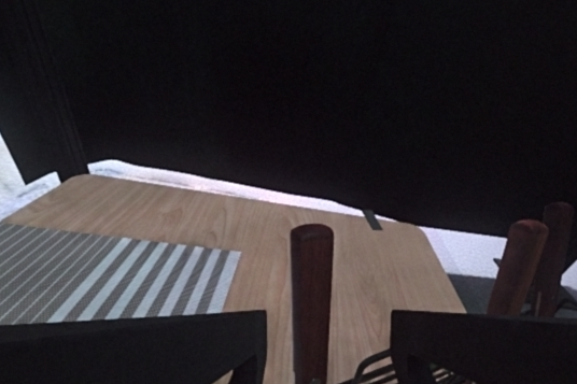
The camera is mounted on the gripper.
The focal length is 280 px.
**Question:** The spot at [130, 230] and the wooden handled utensil at [515, 275], which one is more close to the robot fingers? Tell me briefly.
**Answer:** The wooden handled utensil at [515, 275] sits closer.

**Question:** Move the jaws to point at the spot at [507, 272]: how far each way (cm)? Roughly is fine. Tell me briefly.
**Answer:** Shift it 9 cm right and 0 cm up.

**Question:** How far must the end effector move forward until its tips are level with the spot at [507, 272] (cm)? Roughly is fine. Tell me briefly.
**Answer:** Close to 5 cm.

